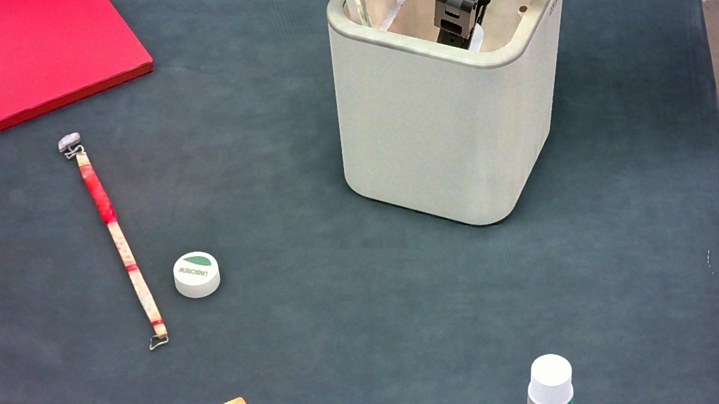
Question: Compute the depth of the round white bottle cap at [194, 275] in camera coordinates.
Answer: It's about 1.3 metres away.

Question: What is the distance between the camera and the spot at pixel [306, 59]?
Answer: It's about 1.4 metres away.

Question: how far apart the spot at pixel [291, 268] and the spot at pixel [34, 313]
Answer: I'd say 0.2 metres.

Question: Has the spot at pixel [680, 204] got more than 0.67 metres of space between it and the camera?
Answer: yes

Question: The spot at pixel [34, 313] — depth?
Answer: Looks like 1.3 metres.

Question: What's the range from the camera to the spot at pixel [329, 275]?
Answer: Estimated at 1.3 metres.

